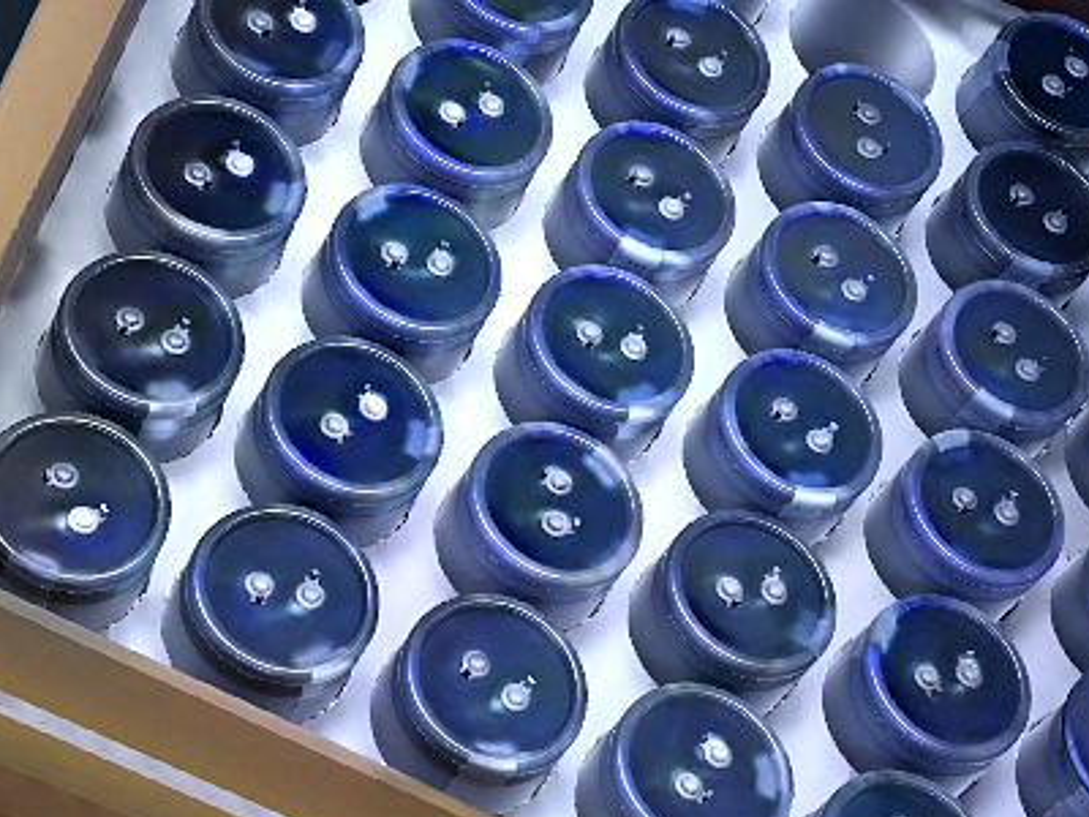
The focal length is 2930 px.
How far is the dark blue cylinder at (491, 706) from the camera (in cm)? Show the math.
Actual span ≈ 3.8 cm
Opposite edges: (400, 645), (563, 754)
Span in the image = √((563 − 400)² + (754 − 645)²) = 196 px
Distance from the camera = focal length × actual span / span in the image = 2930 × 3.8 / 196 = 56.8 cm
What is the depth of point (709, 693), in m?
0.58
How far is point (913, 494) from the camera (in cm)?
62.1
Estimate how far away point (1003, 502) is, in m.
0.63
